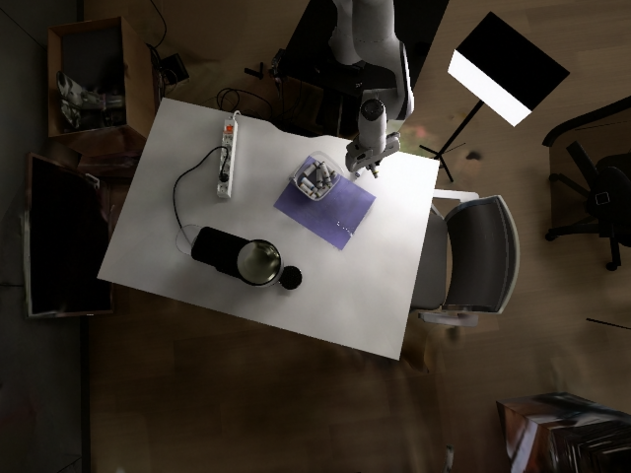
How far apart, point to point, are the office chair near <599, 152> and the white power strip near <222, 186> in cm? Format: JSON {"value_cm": 177}
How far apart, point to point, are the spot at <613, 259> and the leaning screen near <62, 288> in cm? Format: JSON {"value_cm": 299}
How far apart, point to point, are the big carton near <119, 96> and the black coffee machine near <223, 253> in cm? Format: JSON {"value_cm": 133}
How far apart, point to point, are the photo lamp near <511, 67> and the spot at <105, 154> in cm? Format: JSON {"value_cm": 203}
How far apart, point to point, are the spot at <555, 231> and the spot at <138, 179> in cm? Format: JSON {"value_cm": 207}
